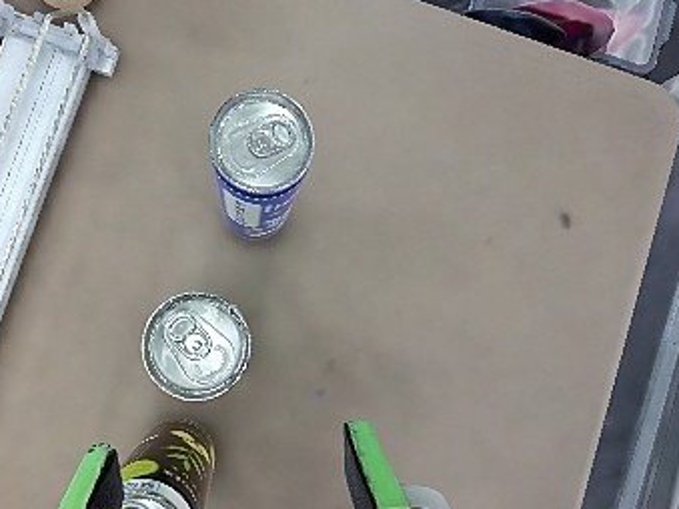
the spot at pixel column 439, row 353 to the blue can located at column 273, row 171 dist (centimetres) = 21.7
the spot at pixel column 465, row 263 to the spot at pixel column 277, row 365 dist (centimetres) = 17.3
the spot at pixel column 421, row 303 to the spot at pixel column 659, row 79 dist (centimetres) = 163.0
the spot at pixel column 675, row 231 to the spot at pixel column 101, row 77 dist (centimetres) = 169.9
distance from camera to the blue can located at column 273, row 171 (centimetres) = 21.3
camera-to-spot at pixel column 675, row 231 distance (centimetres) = 154.1
